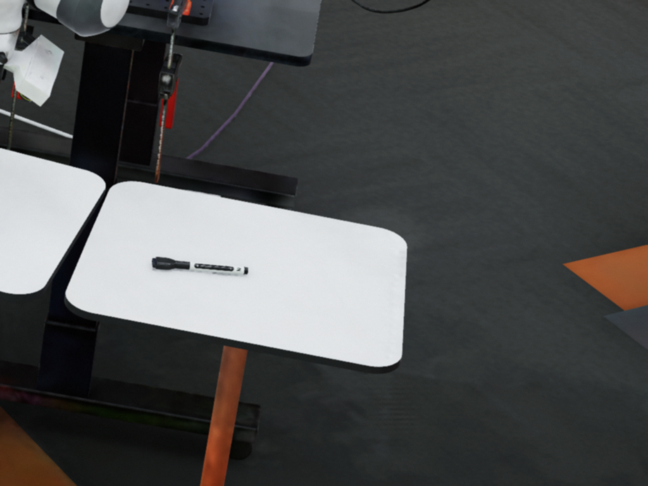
**Give me the depth of the table at pixel (314, 281). I need it in centimeters. Answer in JSON.**
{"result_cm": 330}

**How far from the camera would you say pixel (388, 305) is in centimeters? Answer in JSON.**
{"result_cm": 328}

**Please compute the straight-line distance between the table at pixel (314, 281) and pixel (168, 452). I need it in centimeters. Answer in JSON.**
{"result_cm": 82}

**how far apart pixel (439, 250) and pixel (404, 216)
I need it in centimeters. Answer in JSON.**
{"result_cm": 13}

**Pixel (439, 250) is how far from the camera in centimeters? Answer in JSON.**
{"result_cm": 477}

**In this picture, how far from the camera is pixel (168, 452) in centimeters? Answer in JSON.**
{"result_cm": 404}

